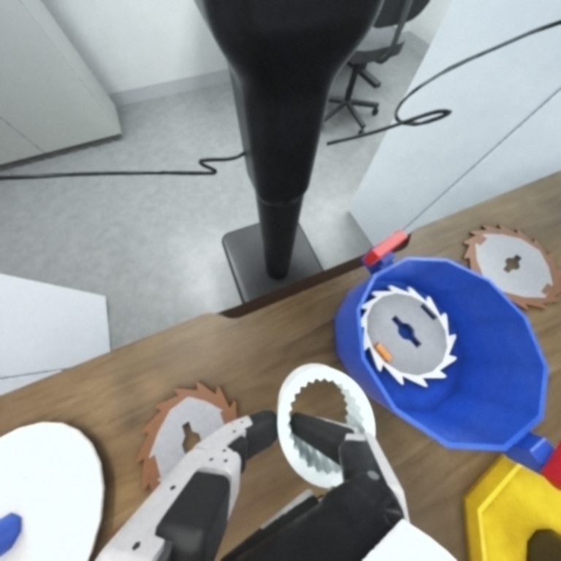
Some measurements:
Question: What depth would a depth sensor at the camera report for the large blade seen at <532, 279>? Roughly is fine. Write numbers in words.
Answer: Twenty-eight centimetres

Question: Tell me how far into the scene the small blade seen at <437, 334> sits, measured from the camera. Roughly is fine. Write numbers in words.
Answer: Twenty-three centimetres

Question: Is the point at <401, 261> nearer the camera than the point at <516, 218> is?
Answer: Yes

